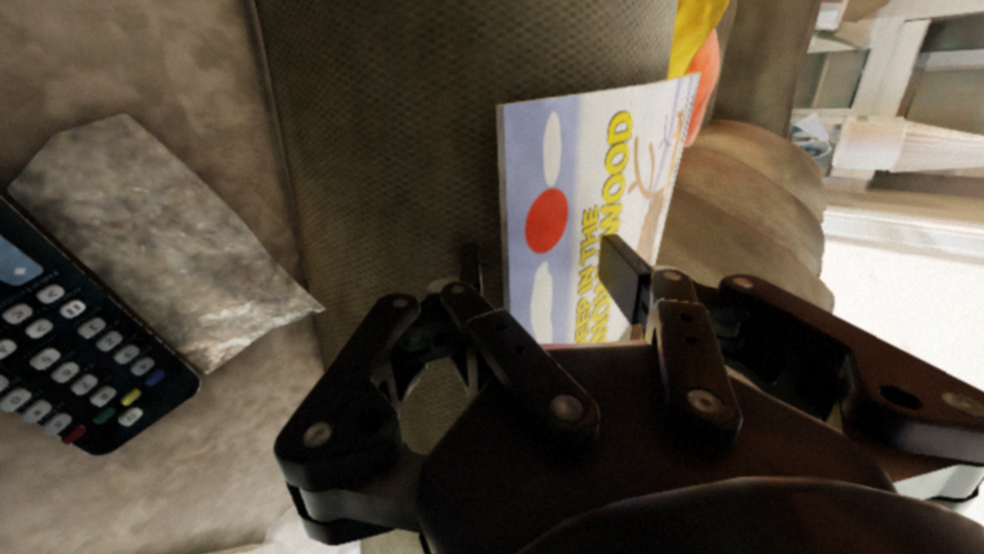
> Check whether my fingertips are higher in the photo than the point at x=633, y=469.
Yes
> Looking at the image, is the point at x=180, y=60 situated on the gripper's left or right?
Left
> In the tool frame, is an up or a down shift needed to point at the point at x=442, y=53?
Up
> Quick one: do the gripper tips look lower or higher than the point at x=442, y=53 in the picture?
Lower
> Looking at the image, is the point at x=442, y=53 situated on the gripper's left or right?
Left
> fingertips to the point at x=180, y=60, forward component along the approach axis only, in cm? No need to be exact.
About 3 cm
